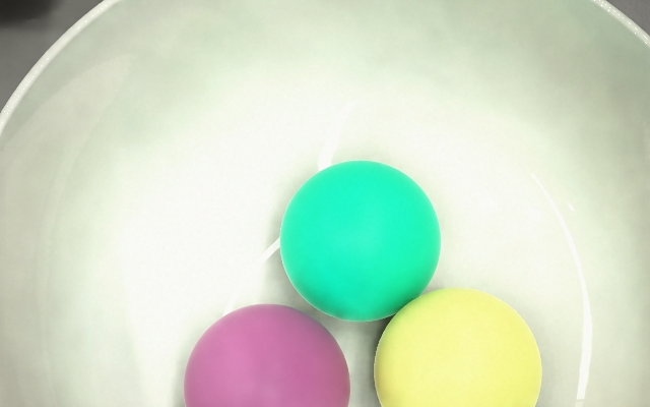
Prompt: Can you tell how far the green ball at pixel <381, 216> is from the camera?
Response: Maybe 0.350 m.

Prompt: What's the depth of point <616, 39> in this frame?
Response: Roughly 0.347 m from the viewpoint.

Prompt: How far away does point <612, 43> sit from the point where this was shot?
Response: About 0.349 m.

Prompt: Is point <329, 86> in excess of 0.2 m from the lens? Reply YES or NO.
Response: YES

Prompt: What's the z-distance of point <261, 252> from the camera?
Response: Estimated at 0.387 m.

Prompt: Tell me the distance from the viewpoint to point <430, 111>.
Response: It's about 0.388 m away.

